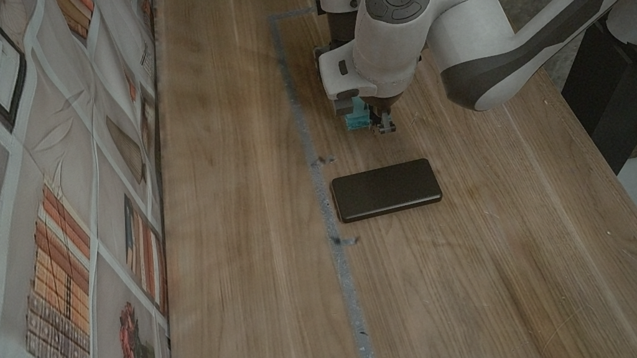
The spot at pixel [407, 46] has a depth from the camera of 0.62 m.
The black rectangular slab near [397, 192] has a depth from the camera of 0.86 m.
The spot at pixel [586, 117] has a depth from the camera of 1.18 m.
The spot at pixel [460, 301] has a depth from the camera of 0.77 m.
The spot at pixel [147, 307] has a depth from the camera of 0.73 m.
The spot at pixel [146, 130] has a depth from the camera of 1.03 m.
